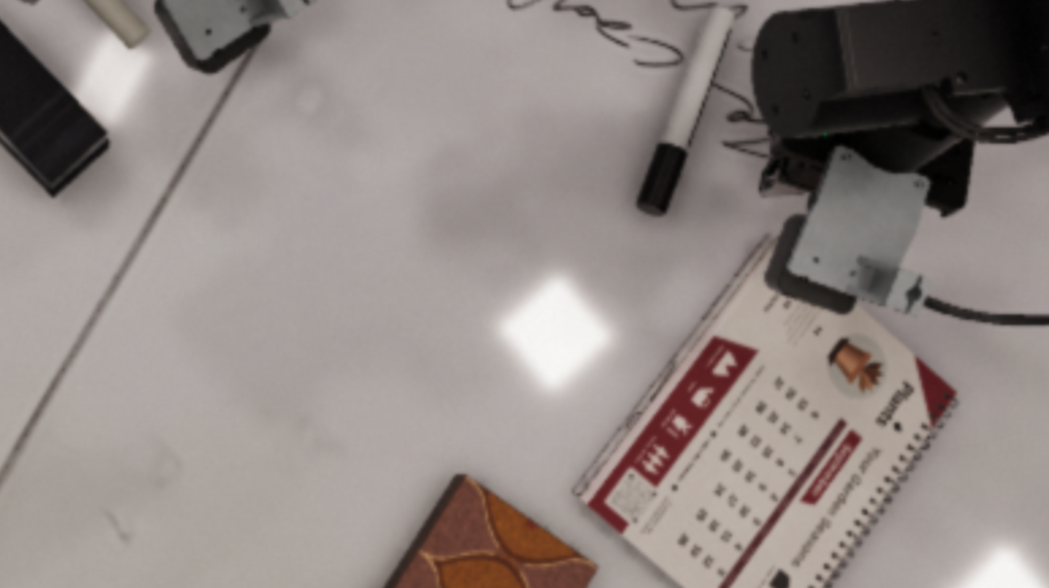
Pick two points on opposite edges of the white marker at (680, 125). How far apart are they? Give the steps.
Actual size ≈ 14.1 cm
Edge pixels: (649, 213), (723, 8)
Size in pixels = √((723 − 649)² + (213 − 8)²) = 218 px
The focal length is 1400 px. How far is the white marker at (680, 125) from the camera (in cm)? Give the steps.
Distance from the camera = focal length × actual size ÷ size in pixels = 1400 × 14.1 ÷ 218 = 90.6 cm
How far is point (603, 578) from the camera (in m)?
0.835
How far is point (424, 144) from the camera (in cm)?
84.7
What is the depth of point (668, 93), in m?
0.878
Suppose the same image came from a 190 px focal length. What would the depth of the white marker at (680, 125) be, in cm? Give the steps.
Distance from the camera = focal length × actual size ÷ size in pixels = 190 × 14.1 ÷ 218 = 12.3 cm
